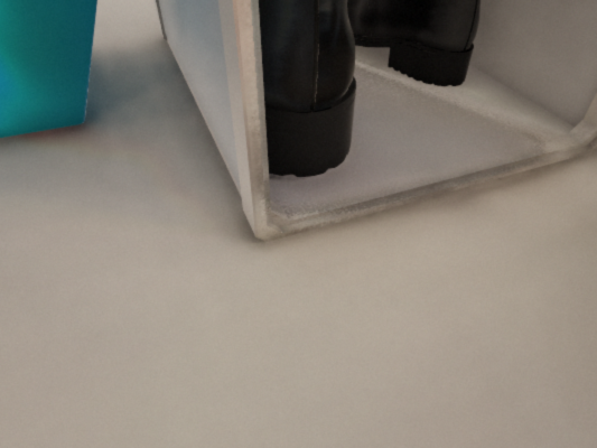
Operator: I'm wondering how far the surface at (334, 182) is from the surface at (566, 19).
Robot: ~7.3 inches
Operator: Please report the distance between the lens and the surface at (386, 177).
Robot: ~9.2 inches
Operator: does the surface at (334, 182) exceed 4 inches in distance from the camera
(yes/no)
Robot: yes
Operator: Compute the depth of the surface at (479, 111) in camera coordinates.
Robot: ~11.4 inches
Operator: Depth reading at the surface at (477, 171)?
Robot: ~9.4 inches
Operator: If I'm looking through this camera, how far away is the surface at (501, 11)?
Robot: ~12.1 inches
Operator: What is the true 3D distance from the surface at (386, 177) to the surface at (501, 11)?
Robot: ~7.1 inches
